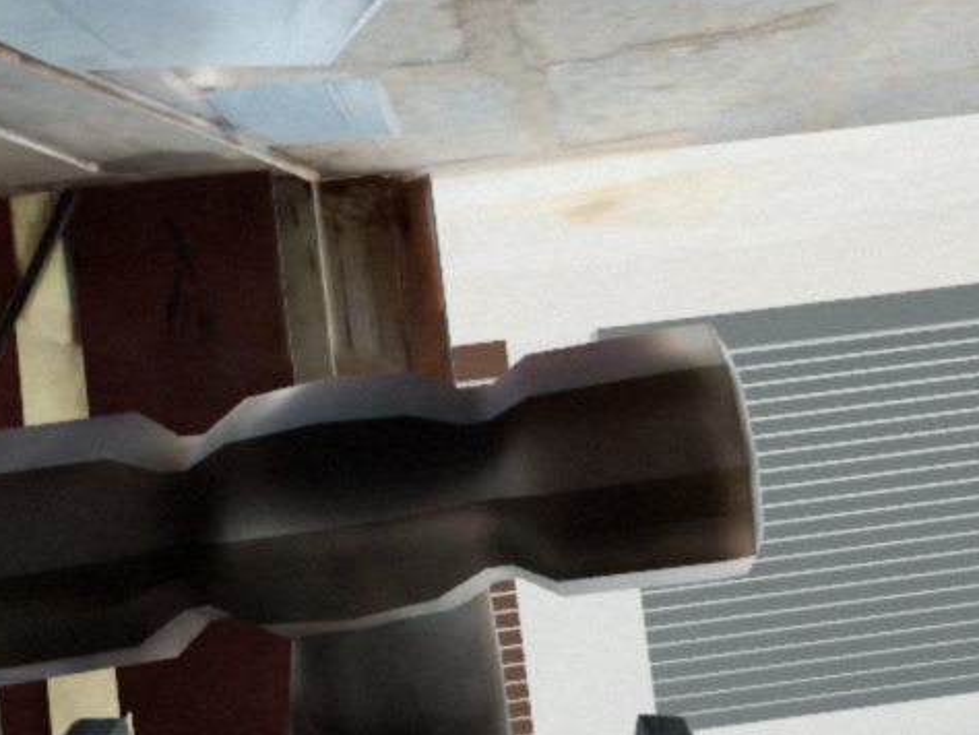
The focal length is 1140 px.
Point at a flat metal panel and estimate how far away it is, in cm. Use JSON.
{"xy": [294, 118], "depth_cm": 145.3}
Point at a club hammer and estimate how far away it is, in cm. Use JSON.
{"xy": [626, 488], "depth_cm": 12.4}
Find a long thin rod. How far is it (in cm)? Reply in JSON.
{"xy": [71, 155], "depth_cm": 147.3}
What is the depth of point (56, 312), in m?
1.669
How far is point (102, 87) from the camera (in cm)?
121.5
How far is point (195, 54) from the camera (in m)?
1.061
